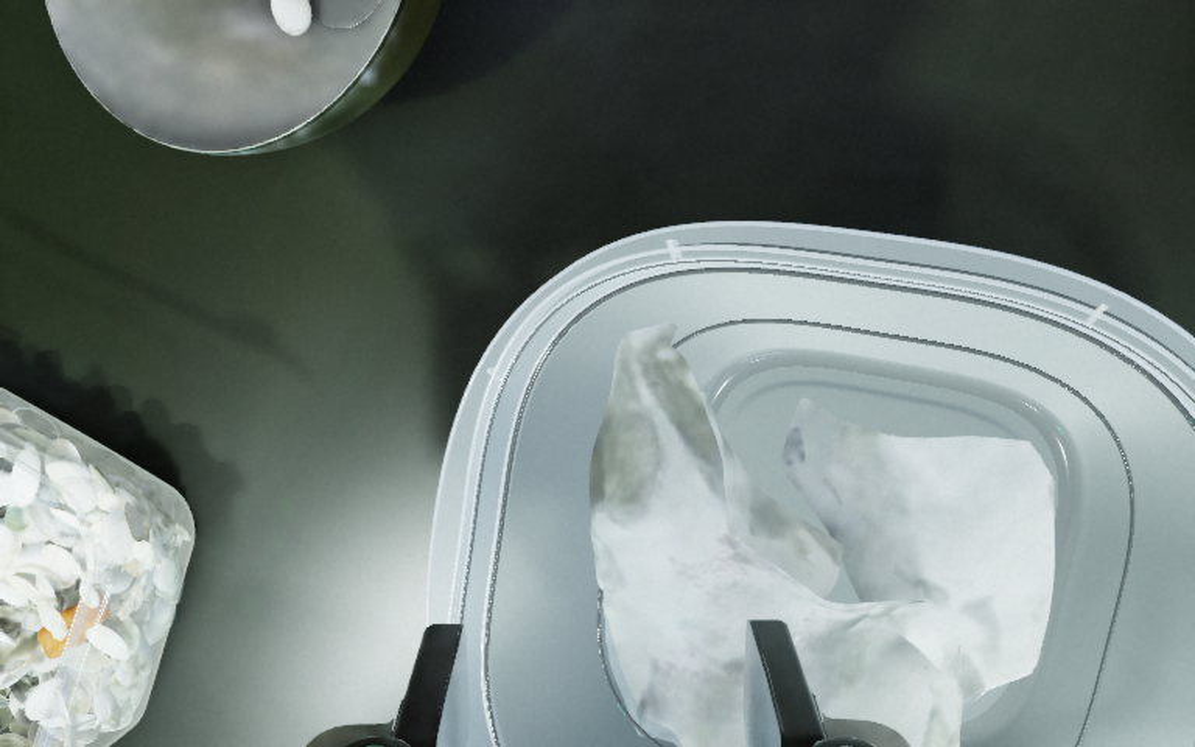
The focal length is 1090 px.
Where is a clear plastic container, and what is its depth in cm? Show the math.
Pixel: (119, 637)
Edge pixels: (91, 439), (124, 734)
Apparent size = √((124 - 91)² + (734 - 439)²) = 297 px
True size ≈ 10.1 cm
Distance = focal length · true size / apparent size = 1090 · 10.1 / 297 = 37.1 cm
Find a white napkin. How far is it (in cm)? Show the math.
Pixel: (965, 564)
Edge pixels: (590, 534), (1054, 534)
Apparent size = 1054 - 590 = 464 px
True size ≈ 11.4 cm
Distance = focal length · true size / apparent size = 1090 · 11.4 / 464 = 26.8 cm
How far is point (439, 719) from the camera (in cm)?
15.7
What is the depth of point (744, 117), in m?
0.299
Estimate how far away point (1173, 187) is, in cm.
26.5
